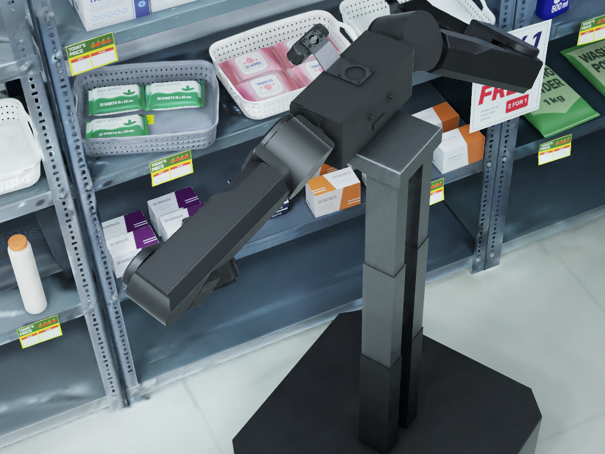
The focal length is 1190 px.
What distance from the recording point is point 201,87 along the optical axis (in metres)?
2.890

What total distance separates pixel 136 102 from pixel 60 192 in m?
0.308

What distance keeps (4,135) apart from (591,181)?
6.167 feet

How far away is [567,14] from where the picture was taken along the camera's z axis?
10.094ft

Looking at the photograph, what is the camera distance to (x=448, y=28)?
269.9 centimetres

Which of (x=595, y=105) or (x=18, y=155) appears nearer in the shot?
(x=18, y=155)

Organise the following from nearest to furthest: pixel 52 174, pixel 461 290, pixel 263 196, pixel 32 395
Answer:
pixel 263 196
pixel 52 174
pixel 32 395
pixel 461 290

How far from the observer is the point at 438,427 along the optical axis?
2.956 metres

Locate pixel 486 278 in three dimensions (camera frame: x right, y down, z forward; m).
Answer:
(0.555, 0.156, 3.599)

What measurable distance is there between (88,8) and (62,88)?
0.604 ft

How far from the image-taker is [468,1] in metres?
3.062

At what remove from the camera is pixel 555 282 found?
11.752 ft

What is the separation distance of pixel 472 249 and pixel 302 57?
4.954 ft

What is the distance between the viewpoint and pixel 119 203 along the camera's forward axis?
10.487 feet

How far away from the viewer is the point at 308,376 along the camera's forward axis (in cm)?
307.4

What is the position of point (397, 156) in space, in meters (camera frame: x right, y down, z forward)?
(0.178, -0.133, 2.235)

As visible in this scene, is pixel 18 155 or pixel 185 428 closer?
pixel 18 155
